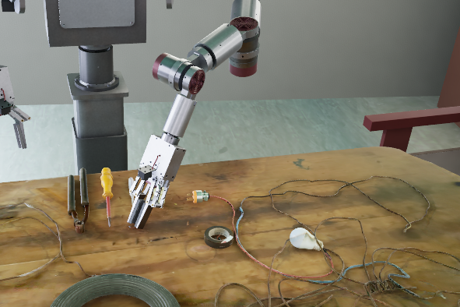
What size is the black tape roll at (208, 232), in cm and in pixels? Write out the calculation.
Real size ≈ 6.8 cm
Opposite edges: (203, 237), (233, 237)
Apparent size = 233 - 203 = 30 px
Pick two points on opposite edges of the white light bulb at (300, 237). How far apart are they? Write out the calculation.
Real size ≈ 6.0 cm
Opposite edges: (289, 236), (315, 240)
Apparent size = sqrt((315 - 289)^2 + (240 - 236)^2) = 26 px
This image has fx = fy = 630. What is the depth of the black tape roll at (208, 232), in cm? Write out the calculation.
Distance = focal length * real size / apparent size = 630 * 6.8 / 30 = 142.8 cm
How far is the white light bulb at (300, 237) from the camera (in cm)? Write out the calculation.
Distance = focal length * real size / apparent size = 630 * 6.0 / 26 = 145.4 cm
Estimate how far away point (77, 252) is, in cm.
140.5
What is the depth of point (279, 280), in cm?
135.7
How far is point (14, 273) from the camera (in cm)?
133.7
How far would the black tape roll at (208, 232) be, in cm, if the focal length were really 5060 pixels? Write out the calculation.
Distance = focal length * real size / apparent size = 5060 * 6.8 / 30 = 1146.9 cm
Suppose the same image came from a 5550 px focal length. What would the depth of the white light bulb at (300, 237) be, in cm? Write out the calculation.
Distance = focal length * real size / apparent size = 5550 * 6.0 / 26 = 1280.8 cm
